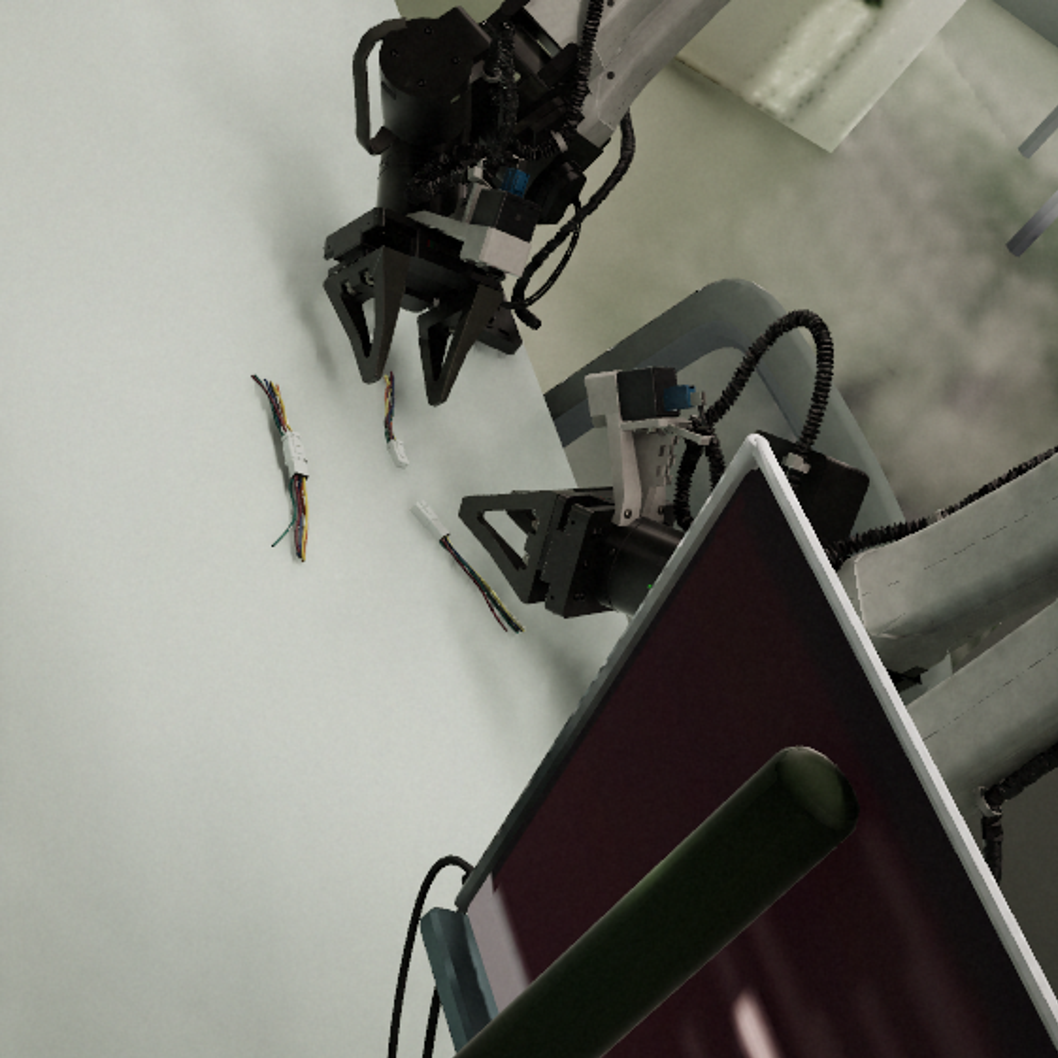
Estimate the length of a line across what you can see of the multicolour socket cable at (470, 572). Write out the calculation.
True span: about 10.1 cm
Edges: (416, 503), (518, 633)
Span in the image = sqrt((518 - 416)^2 + (633 - 503)^2) = 165 px
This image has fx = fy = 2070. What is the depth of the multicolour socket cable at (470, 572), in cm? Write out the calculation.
Depth = focal length * true span / span in the image = 2070 * 10.1 / 165 = 126.7 cm
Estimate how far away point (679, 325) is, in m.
1.49
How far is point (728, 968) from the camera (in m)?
0.61
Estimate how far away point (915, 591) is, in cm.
105.1
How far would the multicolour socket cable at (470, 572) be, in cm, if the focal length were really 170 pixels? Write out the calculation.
Depth = focal length * true span / span in the image = 170 * 10.1 / 165 = 10.4 cm
